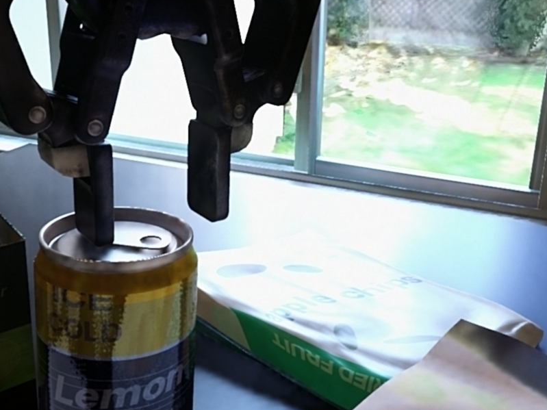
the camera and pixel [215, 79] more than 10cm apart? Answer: yes
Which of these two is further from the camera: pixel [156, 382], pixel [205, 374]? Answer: pixel [205, 374]
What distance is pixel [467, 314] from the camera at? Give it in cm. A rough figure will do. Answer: 45cm
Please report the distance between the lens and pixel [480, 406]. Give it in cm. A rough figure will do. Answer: 25cm
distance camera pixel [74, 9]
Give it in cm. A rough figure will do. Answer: 22cm
